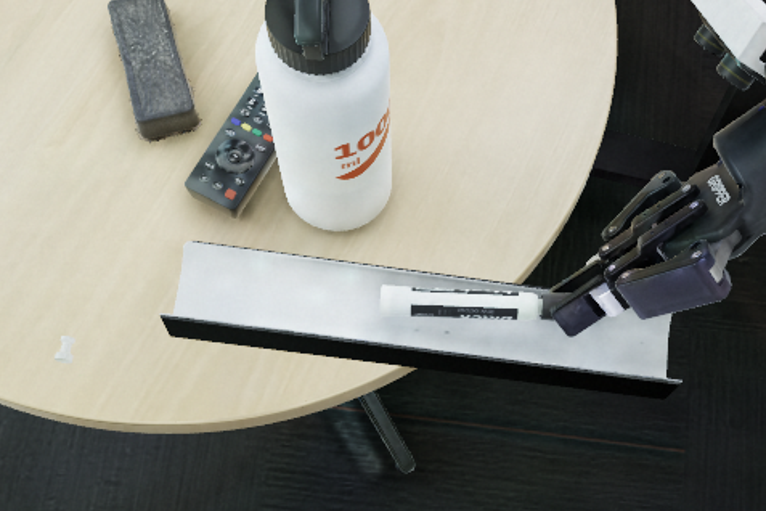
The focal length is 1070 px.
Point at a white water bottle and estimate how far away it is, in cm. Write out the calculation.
Position in the image: (328, 127)
Edge pixels: (271, 129), (389, 119)
Apparent size = sqrt((389 - 271)**2 + (129 - 119)**2) = 118 px
True size ~ 8.6 cm
Depth = focal length * true size / apparent size = 1070 * 8.6 / 118 = 78.0 cm
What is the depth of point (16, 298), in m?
0.864
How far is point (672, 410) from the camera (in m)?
1.579
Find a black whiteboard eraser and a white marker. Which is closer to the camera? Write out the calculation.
Black whiteboard eraser: pixel (151, 57), depth ~ 90.1 cm
White marker: pixel (450, 302), depth ~ 62.5 cm
Comparison: 62.5 < 90.1
Answer: white marker
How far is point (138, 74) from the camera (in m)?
0.895
